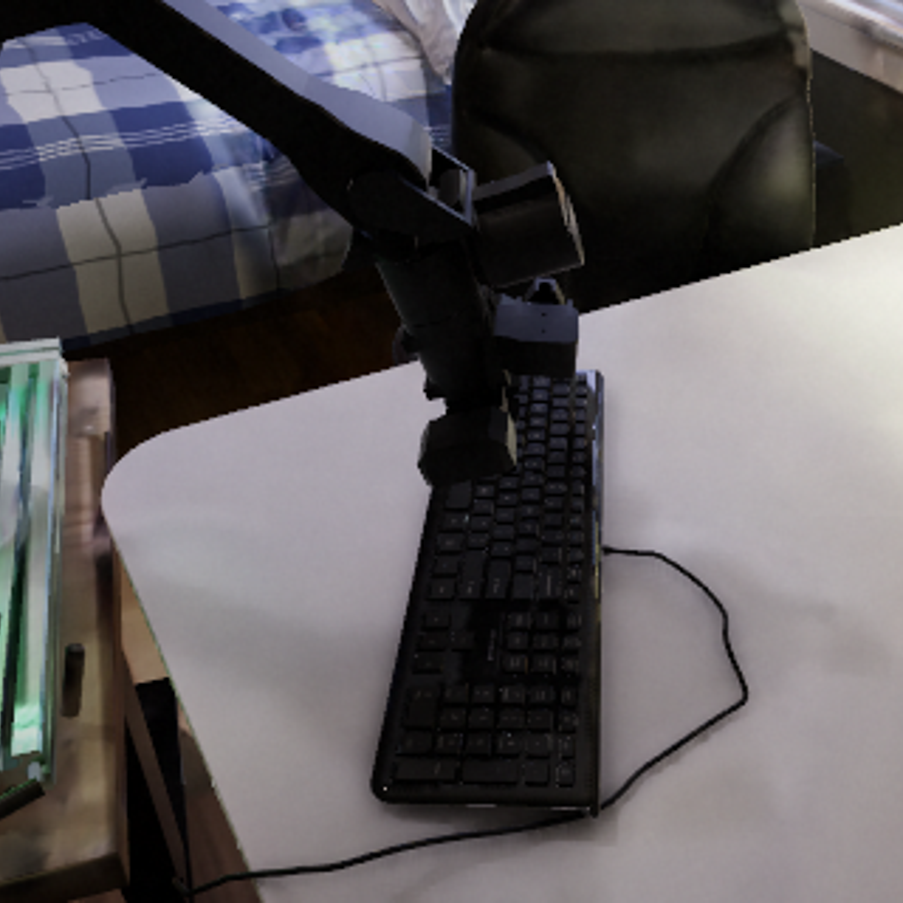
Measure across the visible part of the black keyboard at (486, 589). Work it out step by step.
Physical size ~ 13.9 cm
Edges: (412, 586), (600, 594)
Size in the image = sqrt((600 - 412)**2 + (594 - 586)**2) = 188 px
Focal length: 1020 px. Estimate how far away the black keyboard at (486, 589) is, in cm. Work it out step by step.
Depth = focal length * physical size / size in the image = 1020 * 13.9 / 188 = 75.4 cm
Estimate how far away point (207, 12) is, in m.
0.57
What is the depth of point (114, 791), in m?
0.64
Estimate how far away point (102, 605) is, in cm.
75.7
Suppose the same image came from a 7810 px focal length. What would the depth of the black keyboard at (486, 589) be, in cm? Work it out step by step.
Depth = focal length * physical size / size in the image = 7810 * 13.9 / 188 = 577.4 cm
